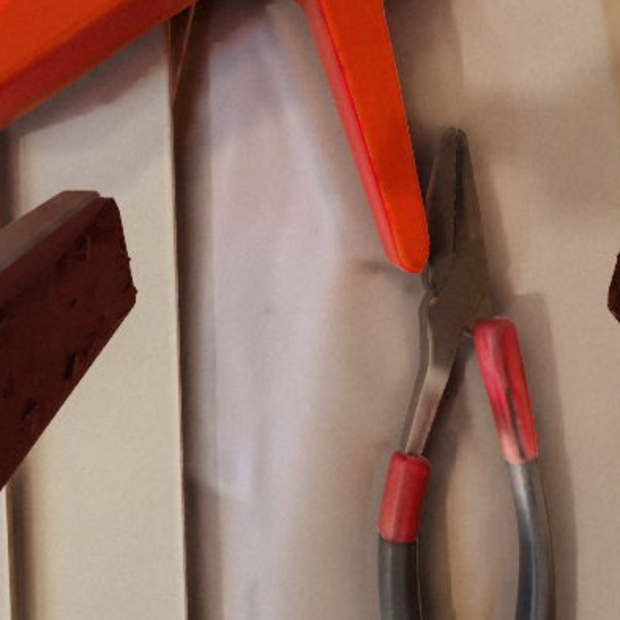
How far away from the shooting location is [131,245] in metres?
0.142

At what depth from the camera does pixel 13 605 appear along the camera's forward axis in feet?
0.477

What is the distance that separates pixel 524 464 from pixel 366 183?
8.8 cm

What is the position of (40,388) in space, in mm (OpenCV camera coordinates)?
(-28, 8, 59)

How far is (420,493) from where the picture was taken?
14.7cm

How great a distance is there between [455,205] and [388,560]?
3.85 inches

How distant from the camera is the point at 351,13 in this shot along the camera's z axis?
124 millimetres

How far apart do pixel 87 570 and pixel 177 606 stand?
0.025 meters

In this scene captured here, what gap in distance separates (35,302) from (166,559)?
0.113 m

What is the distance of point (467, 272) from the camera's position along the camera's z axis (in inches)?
5.72

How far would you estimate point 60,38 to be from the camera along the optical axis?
0.380 ft

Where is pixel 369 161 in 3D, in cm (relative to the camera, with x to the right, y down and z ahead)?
(1.5, -3.7, 12.9)

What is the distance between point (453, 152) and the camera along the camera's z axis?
0.476 ft

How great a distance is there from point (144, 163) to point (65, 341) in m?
0.088

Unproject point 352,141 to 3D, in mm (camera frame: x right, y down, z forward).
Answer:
(12, -45, 140)

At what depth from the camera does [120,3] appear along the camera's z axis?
117mm

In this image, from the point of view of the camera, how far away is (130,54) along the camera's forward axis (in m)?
0.138
